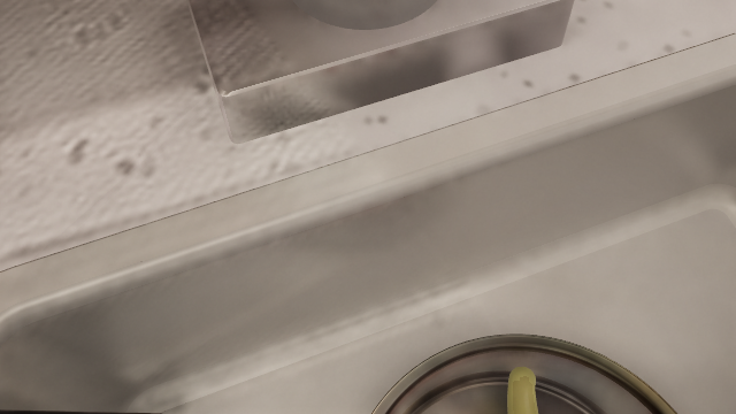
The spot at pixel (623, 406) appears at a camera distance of 175 mm.
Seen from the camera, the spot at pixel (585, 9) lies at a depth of 174 mm.
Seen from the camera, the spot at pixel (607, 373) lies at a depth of 168 mm.
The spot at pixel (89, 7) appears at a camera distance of 176 mm.
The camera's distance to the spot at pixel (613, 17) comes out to 173 mm.
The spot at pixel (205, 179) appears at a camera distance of 151 mm.
